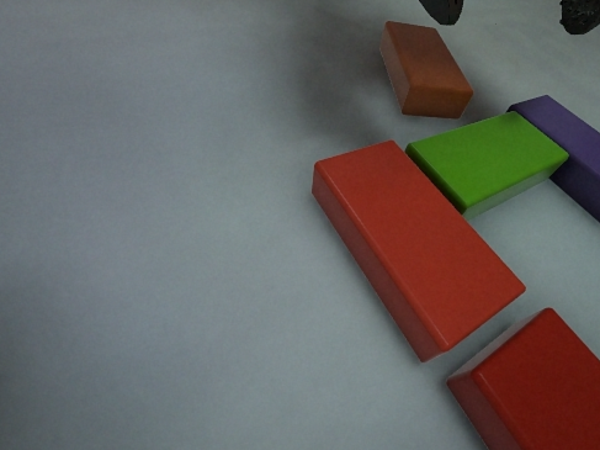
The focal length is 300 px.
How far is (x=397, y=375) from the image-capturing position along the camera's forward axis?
0.229ft

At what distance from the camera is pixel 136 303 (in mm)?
81

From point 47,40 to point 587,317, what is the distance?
0.223 meters

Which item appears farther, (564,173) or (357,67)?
(357,67)

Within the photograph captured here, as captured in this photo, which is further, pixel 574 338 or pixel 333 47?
pixel 333 47

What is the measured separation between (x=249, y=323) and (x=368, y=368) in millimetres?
31

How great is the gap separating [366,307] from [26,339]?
74 mm

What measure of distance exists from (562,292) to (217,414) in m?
0.101

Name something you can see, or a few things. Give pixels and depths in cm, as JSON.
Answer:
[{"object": "light red block", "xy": [446, 255], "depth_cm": 7.0}, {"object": "orange short block", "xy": [444, 84], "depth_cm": 11.5}]

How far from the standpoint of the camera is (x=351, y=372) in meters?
0.071

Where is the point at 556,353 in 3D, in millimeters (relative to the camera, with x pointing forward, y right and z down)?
(57, 57, 28)

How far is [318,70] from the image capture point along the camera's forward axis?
0.469 feet

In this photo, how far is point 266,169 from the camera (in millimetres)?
106

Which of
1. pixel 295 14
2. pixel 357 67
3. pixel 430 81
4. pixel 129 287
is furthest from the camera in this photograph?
pixel 295 14

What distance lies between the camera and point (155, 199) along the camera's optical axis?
98 mm

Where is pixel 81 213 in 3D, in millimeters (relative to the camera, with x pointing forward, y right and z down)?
(95, -56, -4)

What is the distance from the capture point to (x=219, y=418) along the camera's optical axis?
67 millimetres

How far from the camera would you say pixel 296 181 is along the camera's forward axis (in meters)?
0.103
